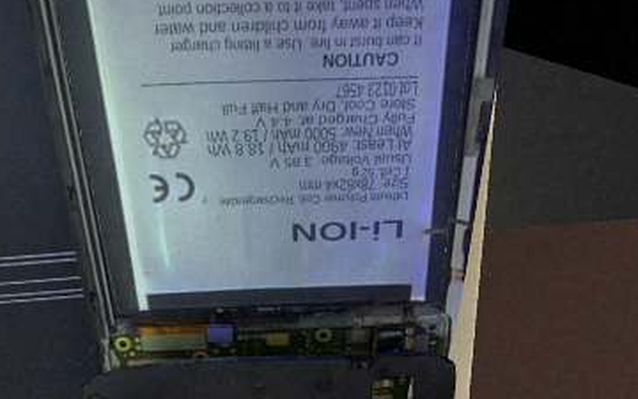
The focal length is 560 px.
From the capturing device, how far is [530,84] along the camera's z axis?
0.620 metres

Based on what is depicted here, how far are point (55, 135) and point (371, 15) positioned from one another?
0.054 metres

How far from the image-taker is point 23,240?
0.106 m

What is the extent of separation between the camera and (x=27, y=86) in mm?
96

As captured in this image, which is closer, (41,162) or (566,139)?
(41,162)

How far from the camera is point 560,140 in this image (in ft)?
2.121

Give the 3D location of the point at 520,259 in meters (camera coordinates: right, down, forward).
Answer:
(0.346, 0.107, 0.984)

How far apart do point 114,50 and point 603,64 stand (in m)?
0.293

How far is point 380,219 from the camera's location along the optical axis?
0.100 meters

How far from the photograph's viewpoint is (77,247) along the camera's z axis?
100 mm

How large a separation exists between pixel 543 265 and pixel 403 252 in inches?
38.22

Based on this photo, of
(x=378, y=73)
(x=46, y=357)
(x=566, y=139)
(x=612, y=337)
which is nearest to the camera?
(x=378, y=73)

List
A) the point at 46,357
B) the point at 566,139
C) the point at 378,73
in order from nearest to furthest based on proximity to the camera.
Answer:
1. the point at 378,73
2. the point at 46,357
3. the point at 566,139

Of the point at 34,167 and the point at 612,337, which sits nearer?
the point at 34,167

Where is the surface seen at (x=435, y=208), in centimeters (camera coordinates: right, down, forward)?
(2.0, 0.2, 10.0)

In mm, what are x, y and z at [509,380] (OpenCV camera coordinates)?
(369, 352, 1080)

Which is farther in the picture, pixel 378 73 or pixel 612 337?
pixel 612 337

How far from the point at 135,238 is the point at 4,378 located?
2.06 inches

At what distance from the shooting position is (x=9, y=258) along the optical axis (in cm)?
10.7

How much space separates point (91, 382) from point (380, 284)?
2.15 inches

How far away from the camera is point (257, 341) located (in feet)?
0.363

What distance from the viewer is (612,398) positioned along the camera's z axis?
1121 mm

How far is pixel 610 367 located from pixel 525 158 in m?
0.668
